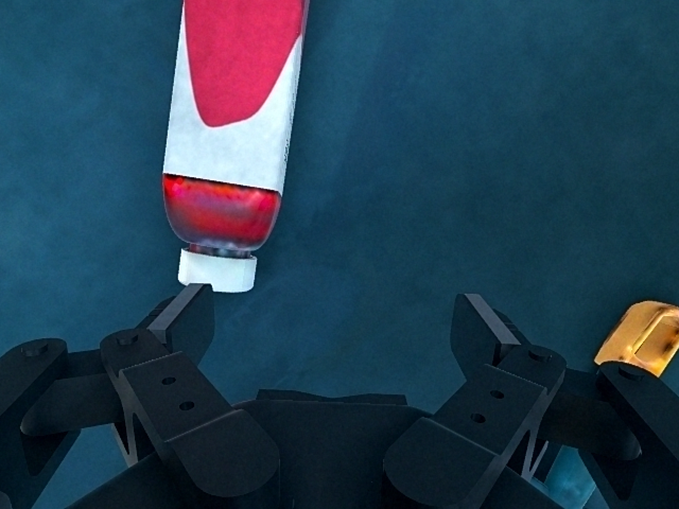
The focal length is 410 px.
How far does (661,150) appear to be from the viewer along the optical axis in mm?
263

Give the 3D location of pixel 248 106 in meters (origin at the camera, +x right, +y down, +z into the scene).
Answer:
(-0.041, -0.067, 0.184)

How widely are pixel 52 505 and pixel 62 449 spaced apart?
21.3 cm

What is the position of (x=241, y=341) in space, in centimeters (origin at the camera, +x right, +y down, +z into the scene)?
(-5.9, 5.3, 24.6)

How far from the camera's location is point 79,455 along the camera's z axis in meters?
0.242

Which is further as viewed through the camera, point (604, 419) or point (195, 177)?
point (195, 177)

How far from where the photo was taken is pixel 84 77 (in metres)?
0.225

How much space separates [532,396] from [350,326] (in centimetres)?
17.8

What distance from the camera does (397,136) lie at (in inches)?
9.67

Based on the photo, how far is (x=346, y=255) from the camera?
248 millimetres

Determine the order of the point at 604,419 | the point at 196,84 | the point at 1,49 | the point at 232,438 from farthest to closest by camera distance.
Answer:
the point at 1,49 > the point at 196,84 > the point at 604,419 > the point at 232,438

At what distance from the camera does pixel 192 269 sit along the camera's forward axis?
197 millimetres

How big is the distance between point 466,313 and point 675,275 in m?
0.225

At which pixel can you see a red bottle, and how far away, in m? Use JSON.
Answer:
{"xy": [215, 122], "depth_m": 0.183}

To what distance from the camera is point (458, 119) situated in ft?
0.815

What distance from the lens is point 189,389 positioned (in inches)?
2.92

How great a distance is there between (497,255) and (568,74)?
118 mm

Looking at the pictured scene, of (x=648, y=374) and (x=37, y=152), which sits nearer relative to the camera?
(x=648, y=374)
